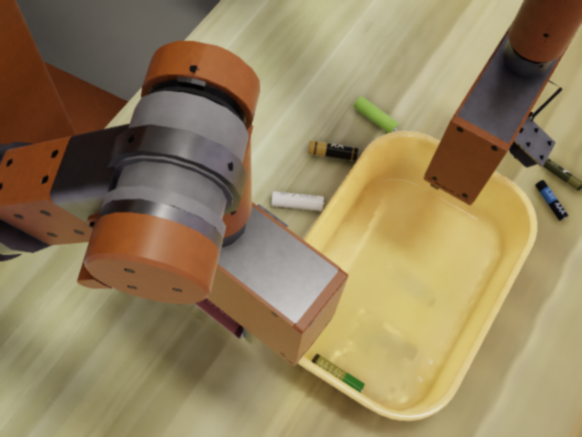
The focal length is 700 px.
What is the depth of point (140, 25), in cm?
168.1
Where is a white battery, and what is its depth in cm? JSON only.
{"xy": [317, 205], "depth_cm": 67.5}
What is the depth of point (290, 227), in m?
0.677
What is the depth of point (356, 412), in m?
0.608
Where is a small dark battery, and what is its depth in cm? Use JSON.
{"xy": [569, 177], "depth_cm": 70.3}
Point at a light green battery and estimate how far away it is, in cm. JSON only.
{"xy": [386, 124], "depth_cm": 71.6}
